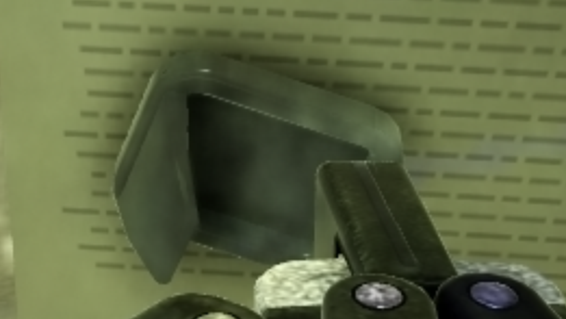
### How far away does the surface at 98,144 sit from the point where this was shot?
The camera is 239mm from the surface at 98,144.

### How far is the surface at 70,257 from the surface at 98,144?
Best guess: 33mm.

### Along the viewing direction, how far away is the surface at 215,157?
Roughly 238mm.

### Please determine how far apart the surface at 215,157 and the surface at 254,163 are.
Around 8mm.

### Range to the surface at 254,163?
The surface at 254,163 sits about 239mm away.

